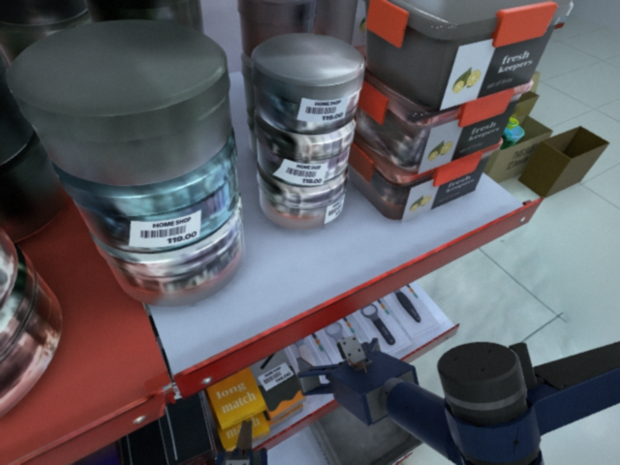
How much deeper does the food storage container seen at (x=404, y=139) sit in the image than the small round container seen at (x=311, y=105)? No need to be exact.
7 cm

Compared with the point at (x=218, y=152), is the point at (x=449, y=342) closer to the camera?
no

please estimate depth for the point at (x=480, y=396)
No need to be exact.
28 cm

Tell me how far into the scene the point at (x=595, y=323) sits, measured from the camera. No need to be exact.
188 cm

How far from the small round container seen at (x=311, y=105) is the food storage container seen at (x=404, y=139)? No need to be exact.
12 cm

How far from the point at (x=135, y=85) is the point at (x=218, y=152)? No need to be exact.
8 cm

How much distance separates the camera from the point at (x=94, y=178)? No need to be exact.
25 cm

